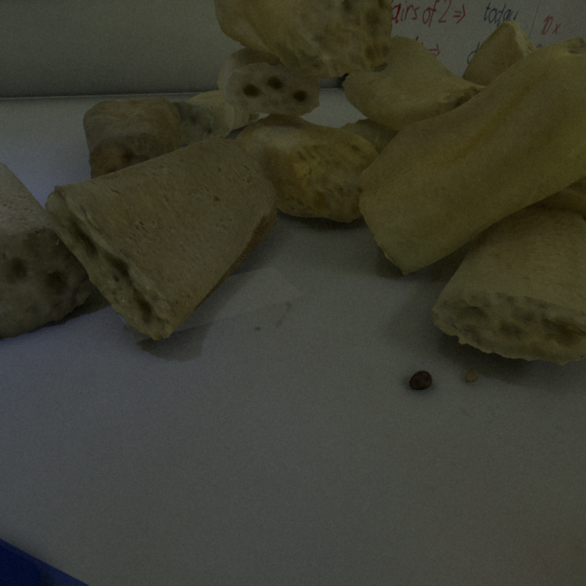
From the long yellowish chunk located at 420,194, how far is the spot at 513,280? Around 6.8 centimeters
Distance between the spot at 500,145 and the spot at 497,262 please Around 6.3 centimeters
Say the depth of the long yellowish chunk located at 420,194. Around 24.9 centimeters
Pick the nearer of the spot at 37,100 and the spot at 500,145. The spot at 500,145
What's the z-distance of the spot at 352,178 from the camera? Around 32.2 centimeters
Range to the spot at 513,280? Around 22.5 centimeters
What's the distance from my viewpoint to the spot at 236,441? Around 17.7 centimeters
